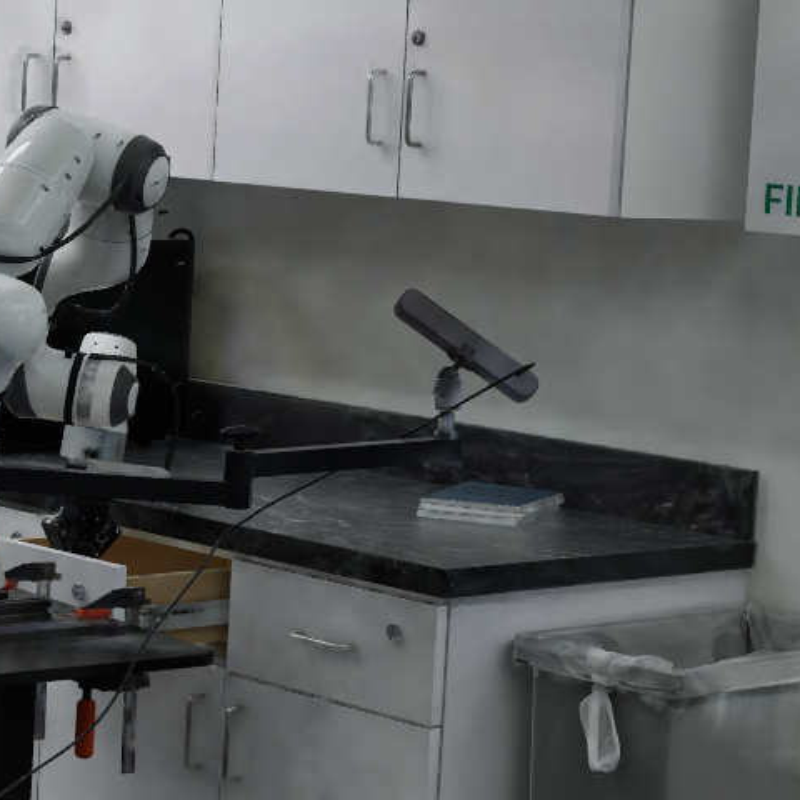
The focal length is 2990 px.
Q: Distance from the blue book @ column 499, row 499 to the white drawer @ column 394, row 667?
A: 0.50 m
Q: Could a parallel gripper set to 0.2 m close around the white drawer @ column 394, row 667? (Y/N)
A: Y
